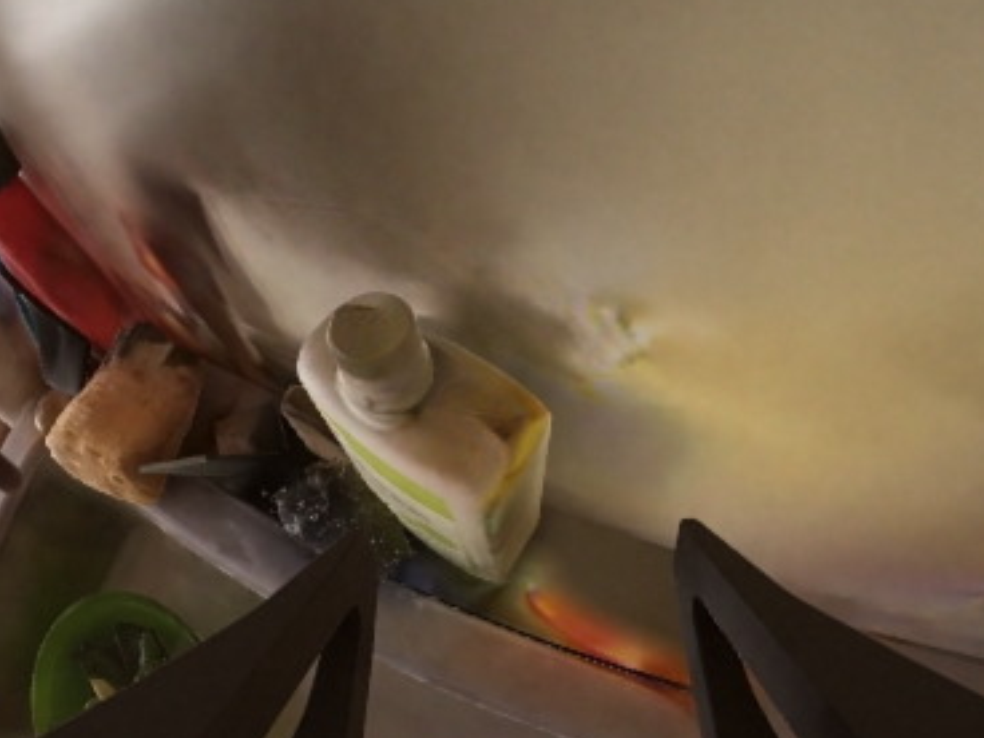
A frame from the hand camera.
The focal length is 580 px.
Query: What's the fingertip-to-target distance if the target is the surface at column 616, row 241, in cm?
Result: about 7.0 centimeters
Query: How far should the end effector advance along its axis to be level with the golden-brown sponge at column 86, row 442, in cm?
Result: about 12.0 centimeters
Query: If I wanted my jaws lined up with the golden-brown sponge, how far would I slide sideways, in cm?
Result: 23.1 centimeters to the left
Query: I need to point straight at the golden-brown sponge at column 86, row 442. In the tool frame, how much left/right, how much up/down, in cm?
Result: 23.1 centimeters to the left / 6.6 centimeters down
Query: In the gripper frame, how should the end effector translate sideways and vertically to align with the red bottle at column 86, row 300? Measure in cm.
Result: 27.3 centimeters to the left / 1.7 centimeters down
